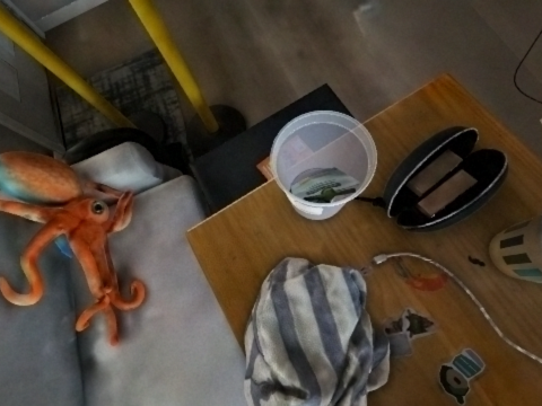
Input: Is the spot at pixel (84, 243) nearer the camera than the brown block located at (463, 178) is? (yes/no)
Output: No
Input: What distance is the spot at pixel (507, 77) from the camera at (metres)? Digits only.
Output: 1.473
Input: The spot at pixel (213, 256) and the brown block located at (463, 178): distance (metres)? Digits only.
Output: 0.371
